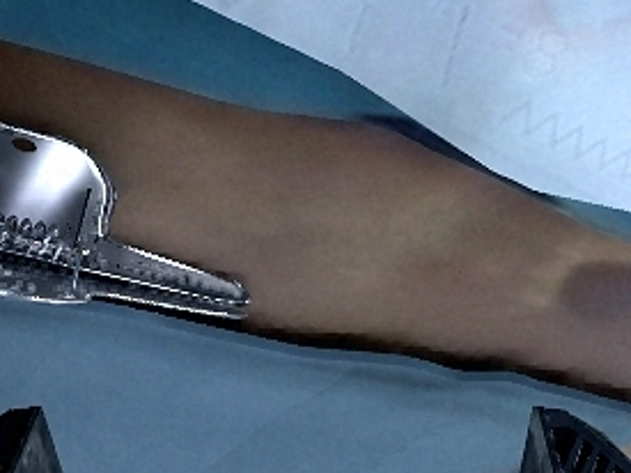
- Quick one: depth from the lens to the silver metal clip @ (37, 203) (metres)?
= 0.225
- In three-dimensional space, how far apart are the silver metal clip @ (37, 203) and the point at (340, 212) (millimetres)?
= 84
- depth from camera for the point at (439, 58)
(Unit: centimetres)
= 15.4
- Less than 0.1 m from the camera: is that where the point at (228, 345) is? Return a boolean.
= False
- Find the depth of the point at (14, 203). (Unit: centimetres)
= 22.6
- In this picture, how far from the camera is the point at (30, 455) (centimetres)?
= 11.7
